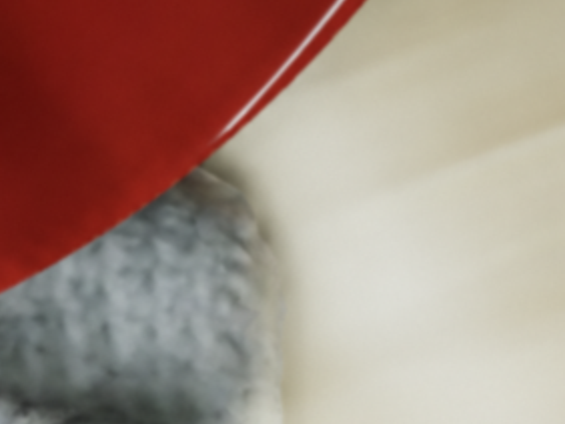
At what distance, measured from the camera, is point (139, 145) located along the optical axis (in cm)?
17.5

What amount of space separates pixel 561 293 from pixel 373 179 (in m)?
0.036

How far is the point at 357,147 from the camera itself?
0.208m

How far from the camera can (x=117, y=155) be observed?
0.176 m

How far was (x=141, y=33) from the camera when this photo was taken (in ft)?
0.561

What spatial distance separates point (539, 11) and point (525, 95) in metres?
0.012

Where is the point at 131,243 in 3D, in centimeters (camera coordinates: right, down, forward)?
(-2.0, 0.4, 20.4)

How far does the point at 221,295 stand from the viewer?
0.210 m

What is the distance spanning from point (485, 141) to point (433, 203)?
0.45 inches

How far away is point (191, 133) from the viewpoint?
0.174 metres

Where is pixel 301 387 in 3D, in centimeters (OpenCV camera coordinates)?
(0.3, 2.6, 22.9)

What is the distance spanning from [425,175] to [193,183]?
0.033 m

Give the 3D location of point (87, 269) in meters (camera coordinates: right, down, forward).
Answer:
(-0.026, 0.008, 0.205)

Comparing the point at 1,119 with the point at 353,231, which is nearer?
the point at 1,119

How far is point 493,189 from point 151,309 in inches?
1.97

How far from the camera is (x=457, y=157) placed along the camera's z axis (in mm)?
211

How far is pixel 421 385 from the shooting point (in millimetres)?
232

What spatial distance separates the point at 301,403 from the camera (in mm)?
231
